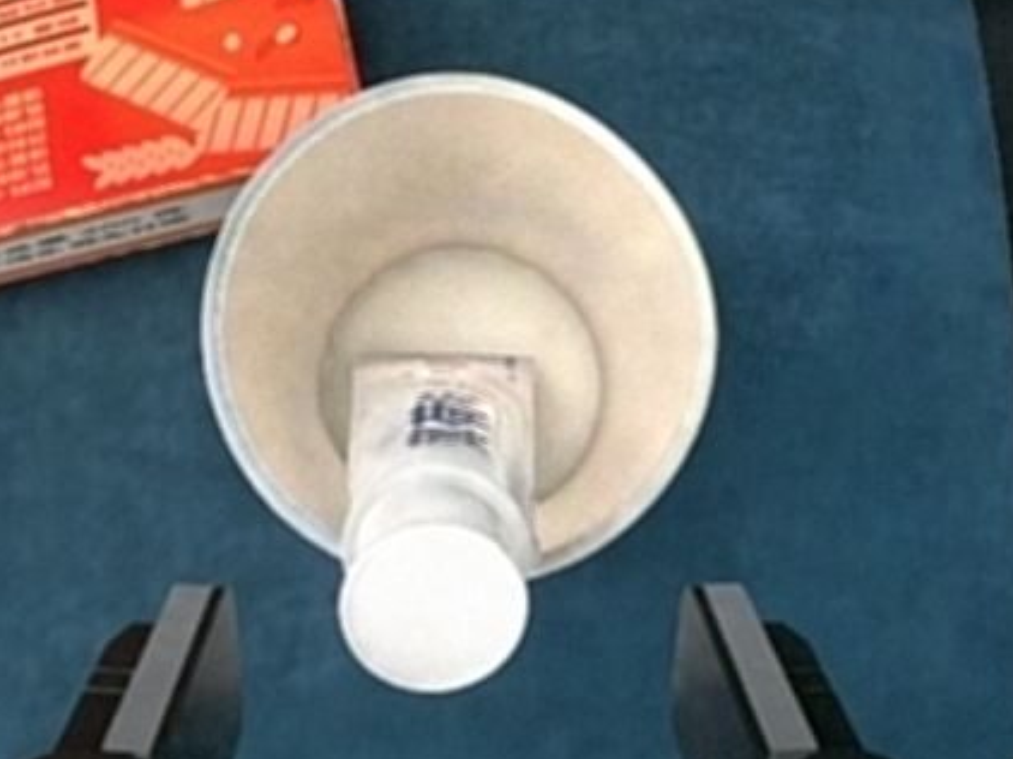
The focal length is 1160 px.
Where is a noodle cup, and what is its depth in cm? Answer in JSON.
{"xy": [565, 275], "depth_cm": 34.5}
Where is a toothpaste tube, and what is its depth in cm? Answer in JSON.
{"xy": [394, 443], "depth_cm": 22.4}
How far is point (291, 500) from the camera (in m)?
0.24
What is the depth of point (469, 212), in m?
0.33
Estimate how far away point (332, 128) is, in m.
0.26
